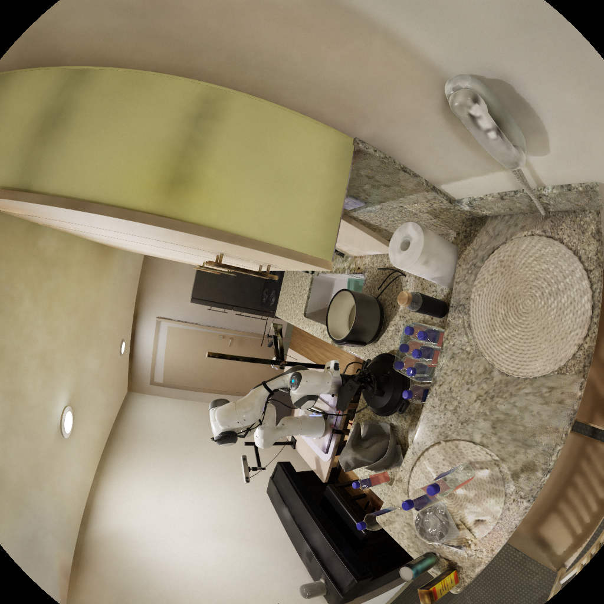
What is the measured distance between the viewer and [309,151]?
506 millimetres

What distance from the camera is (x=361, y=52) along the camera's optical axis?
10.94 inches

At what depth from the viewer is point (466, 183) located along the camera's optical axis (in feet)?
1.88

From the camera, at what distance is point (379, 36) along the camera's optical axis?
23.7 centimetres

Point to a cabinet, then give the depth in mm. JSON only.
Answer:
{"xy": [186, 233], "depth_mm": 437}

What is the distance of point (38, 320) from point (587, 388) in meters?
2.17

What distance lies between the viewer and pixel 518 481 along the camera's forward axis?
0.41 m

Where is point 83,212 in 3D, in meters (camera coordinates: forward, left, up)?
(0.346, 0.391, 0.160)

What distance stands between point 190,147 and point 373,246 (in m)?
1.00

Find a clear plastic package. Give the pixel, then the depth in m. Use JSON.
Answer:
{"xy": [437, 524], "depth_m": 0.533}

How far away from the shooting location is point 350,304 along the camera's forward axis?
137.3 centimetres

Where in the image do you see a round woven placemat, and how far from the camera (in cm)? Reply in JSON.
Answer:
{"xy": [531, 311], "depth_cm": 50.9}

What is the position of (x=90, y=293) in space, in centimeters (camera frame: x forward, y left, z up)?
(151.0, 153.0, 6.2)

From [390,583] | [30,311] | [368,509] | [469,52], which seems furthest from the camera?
[368,509]

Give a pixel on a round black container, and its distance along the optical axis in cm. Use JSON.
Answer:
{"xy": [370, 325], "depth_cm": 117.0}

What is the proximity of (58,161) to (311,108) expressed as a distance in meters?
0.53

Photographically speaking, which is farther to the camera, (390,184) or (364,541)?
(364,541)

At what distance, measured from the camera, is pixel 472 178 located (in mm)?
538

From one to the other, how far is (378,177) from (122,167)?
63.5cm

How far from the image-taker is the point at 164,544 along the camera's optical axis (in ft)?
3.89

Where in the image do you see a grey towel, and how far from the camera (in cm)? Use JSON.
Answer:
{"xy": [380, 446], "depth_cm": 93.9}

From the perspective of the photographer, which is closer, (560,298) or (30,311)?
(560,298)
